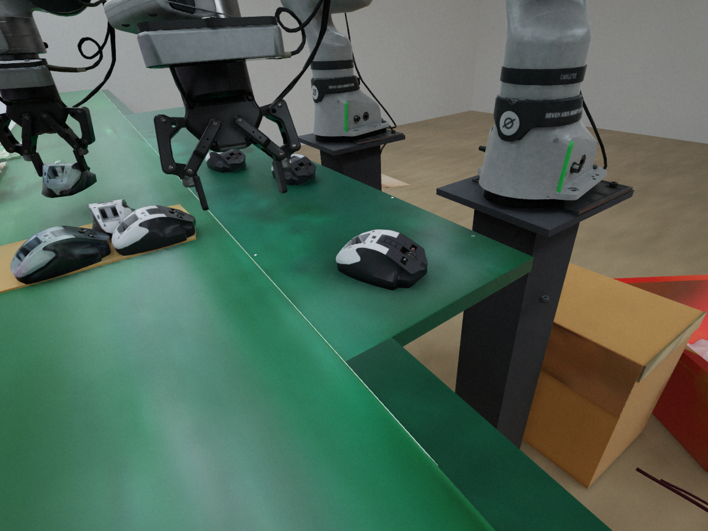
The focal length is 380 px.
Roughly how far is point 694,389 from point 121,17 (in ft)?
4.370

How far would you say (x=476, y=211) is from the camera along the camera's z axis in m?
0.721

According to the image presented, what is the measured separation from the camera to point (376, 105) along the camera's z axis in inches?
42.11

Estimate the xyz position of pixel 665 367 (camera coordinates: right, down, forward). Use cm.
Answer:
(72.1, 23.6, 87.6)

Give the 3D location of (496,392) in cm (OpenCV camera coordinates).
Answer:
(31.7, 28.2, 84.7)

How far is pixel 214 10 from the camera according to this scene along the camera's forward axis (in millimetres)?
365

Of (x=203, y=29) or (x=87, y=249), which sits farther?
(x=87, y=249)

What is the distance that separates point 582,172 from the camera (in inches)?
24.63

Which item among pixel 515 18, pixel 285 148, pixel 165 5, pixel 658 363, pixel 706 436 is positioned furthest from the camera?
pixel 706 436

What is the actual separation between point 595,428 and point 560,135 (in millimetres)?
702

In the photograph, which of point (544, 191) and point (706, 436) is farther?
point (706, 436)

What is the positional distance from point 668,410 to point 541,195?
36.12 inches

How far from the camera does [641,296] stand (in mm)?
922

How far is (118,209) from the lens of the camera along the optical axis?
60.3 cm

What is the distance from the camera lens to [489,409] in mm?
889

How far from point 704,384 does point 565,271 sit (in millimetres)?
544

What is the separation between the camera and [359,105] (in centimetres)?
102.9
